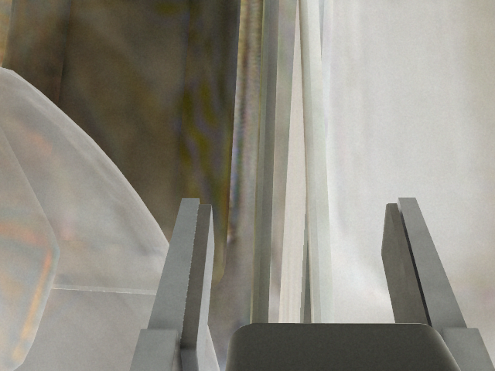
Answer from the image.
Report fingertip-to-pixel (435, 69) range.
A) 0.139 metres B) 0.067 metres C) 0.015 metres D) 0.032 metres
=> A
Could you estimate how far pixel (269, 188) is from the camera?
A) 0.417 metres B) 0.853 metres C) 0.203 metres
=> C
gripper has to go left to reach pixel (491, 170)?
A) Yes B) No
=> B
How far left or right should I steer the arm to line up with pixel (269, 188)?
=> Left by 0.007 metres.
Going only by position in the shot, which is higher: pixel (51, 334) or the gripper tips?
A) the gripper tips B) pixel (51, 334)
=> A
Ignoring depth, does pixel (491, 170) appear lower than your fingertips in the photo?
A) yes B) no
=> B
